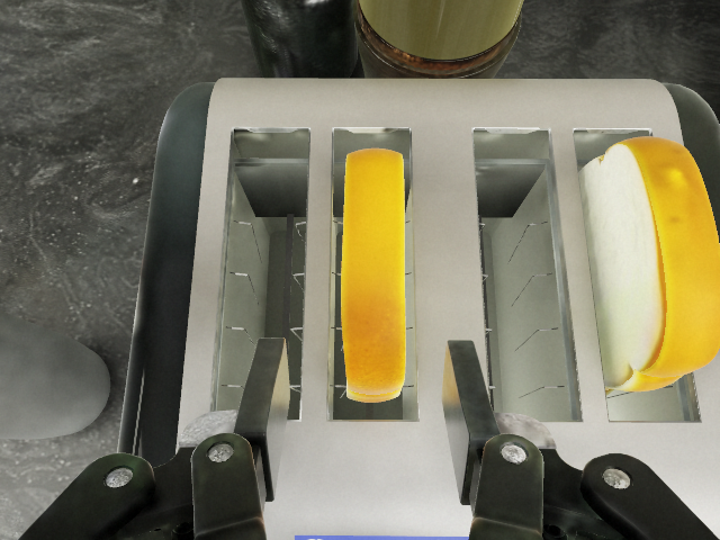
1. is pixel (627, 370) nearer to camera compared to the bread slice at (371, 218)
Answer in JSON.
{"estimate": false}
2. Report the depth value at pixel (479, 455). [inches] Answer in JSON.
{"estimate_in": 4.7}
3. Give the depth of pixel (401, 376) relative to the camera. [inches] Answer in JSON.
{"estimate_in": 7.8}
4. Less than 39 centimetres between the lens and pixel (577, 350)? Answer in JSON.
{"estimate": true}
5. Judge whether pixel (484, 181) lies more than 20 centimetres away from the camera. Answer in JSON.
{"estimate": true}
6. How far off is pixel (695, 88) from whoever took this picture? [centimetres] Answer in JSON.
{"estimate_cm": 49.3}
